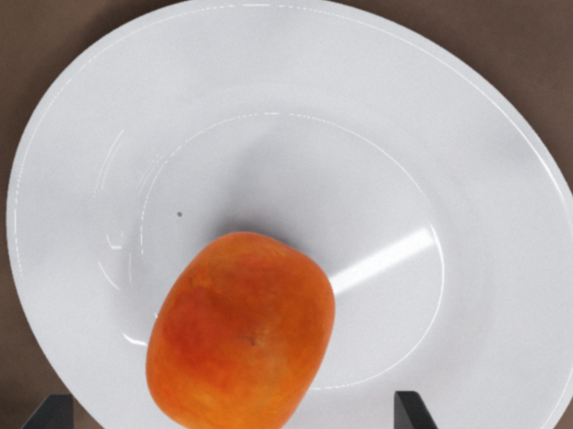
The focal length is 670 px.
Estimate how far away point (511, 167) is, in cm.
21.5
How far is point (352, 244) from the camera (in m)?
0.27
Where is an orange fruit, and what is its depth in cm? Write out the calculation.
Pixel: (203, 339)
Opposite edges: (164, 300), (315, 376)
Size in pixels = sqrt((315 - 164)^2 + (376 - 300)^2) = 169 px
Real size ≈ 5.7 cm
Depth = focal length * real size / size in pixels = 670 * 5.7 / 169 = 22.6 cm
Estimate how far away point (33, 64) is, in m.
0.28
